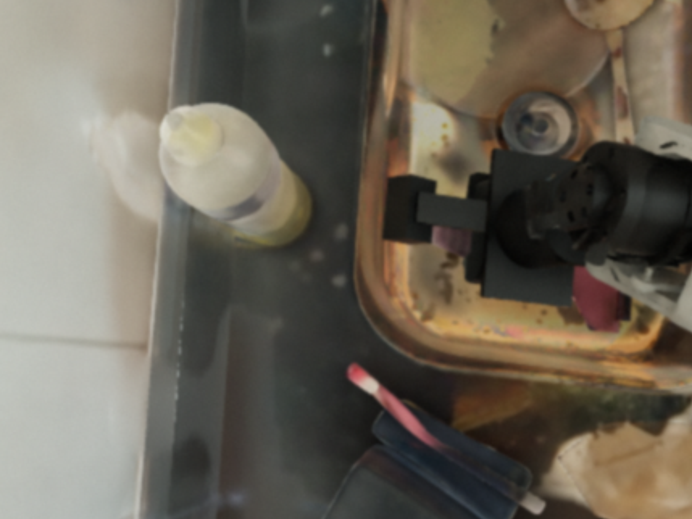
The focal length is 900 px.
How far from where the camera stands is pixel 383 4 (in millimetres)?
725

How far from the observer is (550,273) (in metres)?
0.624

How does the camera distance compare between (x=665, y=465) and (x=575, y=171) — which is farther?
(x=665, y=465)

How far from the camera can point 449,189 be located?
0.843 meters

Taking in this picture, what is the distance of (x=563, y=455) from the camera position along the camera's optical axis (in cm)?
64.8

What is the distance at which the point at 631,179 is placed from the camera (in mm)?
474

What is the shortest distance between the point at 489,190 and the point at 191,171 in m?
0.232

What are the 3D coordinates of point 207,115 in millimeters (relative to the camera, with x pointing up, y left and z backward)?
(74, 71, -457)

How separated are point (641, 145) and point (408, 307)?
1.185 ft

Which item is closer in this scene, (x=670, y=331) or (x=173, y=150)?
(x=173, y=150)

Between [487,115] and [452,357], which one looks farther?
[487,115]

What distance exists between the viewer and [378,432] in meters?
0.615

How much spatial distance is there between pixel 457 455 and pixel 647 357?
0.262m

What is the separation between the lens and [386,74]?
75.2 centimetres

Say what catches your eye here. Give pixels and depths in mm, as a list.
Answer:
- detergent bottle (221,182): 482 mm
- drain strainer (552,118): 853 mm
- pink toothbrush (358,377): 581 mm

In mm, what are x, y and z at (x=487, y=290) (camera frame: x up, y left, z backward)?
(-21, -95, -610)

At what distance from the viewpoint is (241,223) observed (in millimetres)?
562

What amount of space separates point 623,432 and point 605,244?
0.211 m
